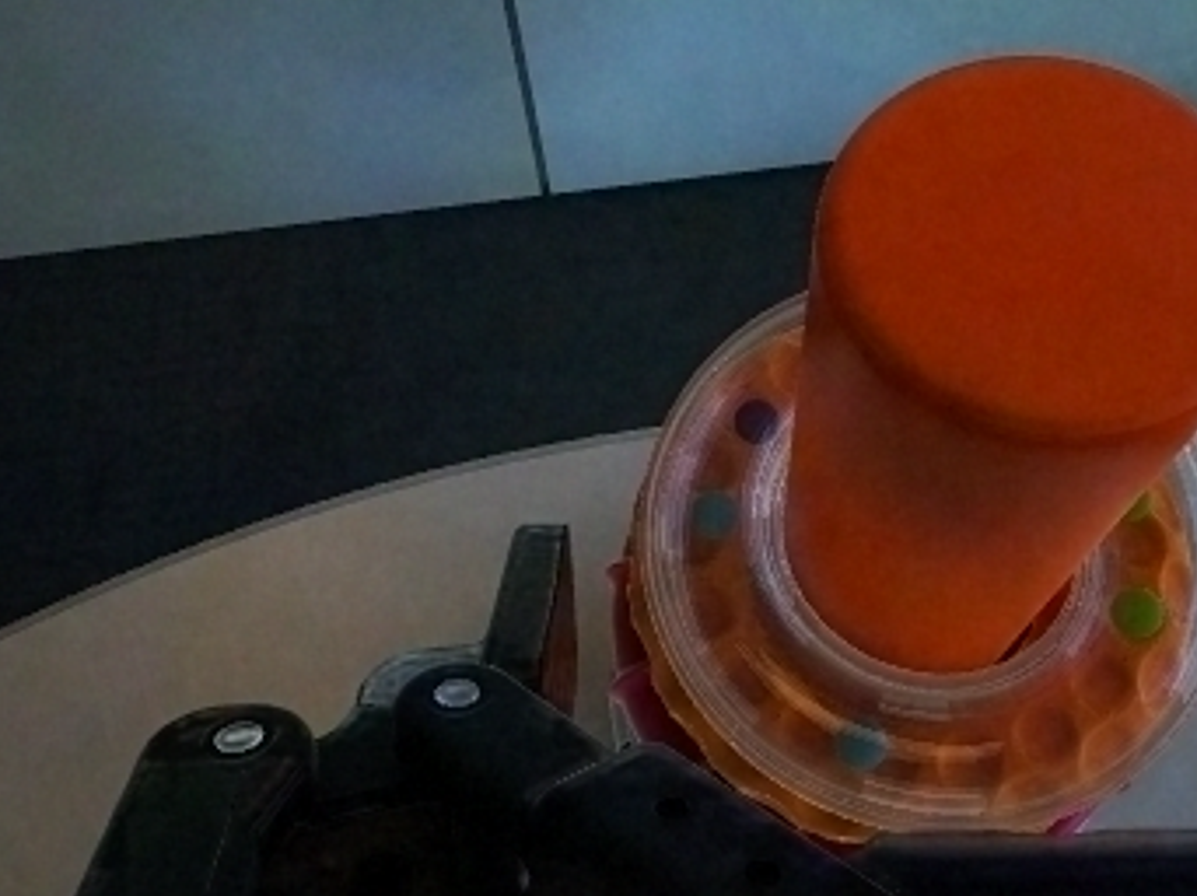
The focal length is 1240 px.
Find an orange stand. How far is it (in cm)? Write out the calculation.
Pixel: (1006, 190)
Edges: (819, 199), (1147, 486)
Apparent size = √((1147 - 819)² + (486 - 199)²) = 436 px
Real size ≈ 3.9 cm
Depth = focal length · real size / apparent size = 1240 · 3.9 / 436 = 11.1 cm
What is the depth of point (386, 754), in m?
0.114
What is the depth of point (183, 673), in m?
0.291
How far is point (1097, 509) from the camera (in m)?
0.117
